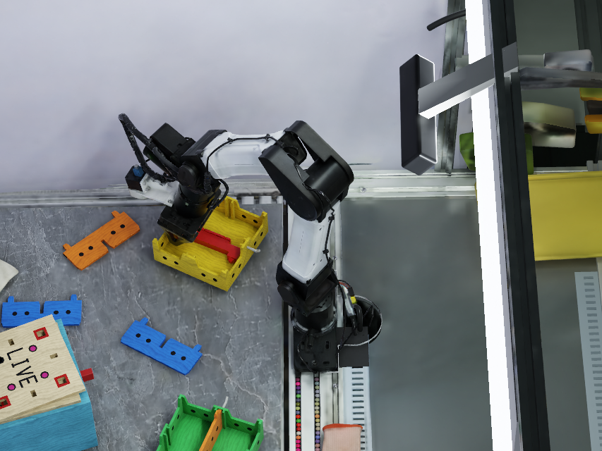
### The blue panel at [140, 334]: less than 22 ft from camera? Write 1 for yes and 0 for no.
1

### How far does the camera sit from the point at [237, 232]? Tell me briefly.
12.9 ft from the camera.

### I'd like to know the distance between the lid at [15, 357] and the blue panel at [140, 334]. Tell me briefly.
Straight line: 0.9 ft.

### What is the distance between the camera and the lid at [15, 357]? Tell me briefly.
11.9 ft.

### For this image, is the orange divider at [89, 244] less than 19 ft away from the camera? Write 1 for yes and 0 for no.
1

